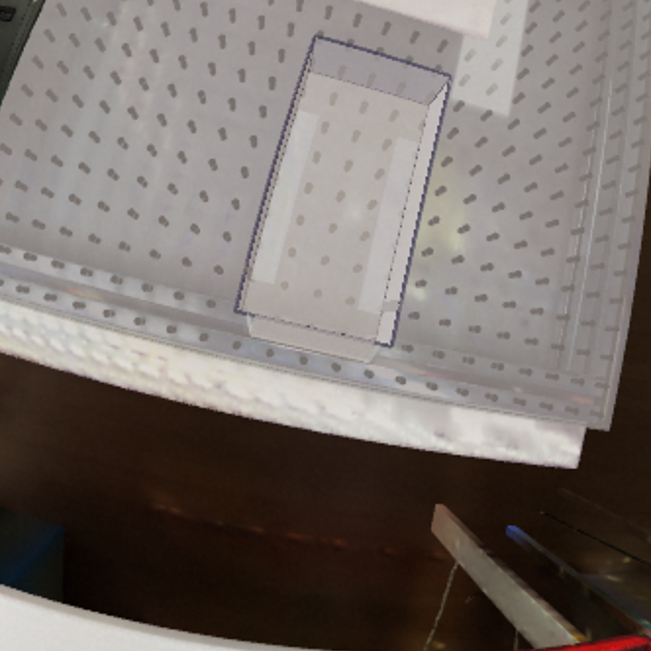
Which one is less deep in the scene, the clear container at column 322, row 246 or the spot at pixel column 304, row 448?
clear container at column 322, row 246
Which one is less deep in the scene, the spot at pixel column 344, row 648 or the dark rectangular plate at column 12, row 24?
dark rectangular plate at column 12, row 24
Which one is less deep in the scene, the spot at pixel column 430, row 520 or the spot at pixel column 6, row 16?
spot at pixel column 6, row 16
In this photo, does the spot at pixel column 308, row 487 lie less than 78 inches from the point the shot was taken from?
yes
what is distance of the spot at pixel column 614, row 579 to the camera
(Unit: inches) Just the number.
47.6
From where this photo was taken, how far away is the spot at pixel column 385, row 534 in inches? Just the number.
47.5
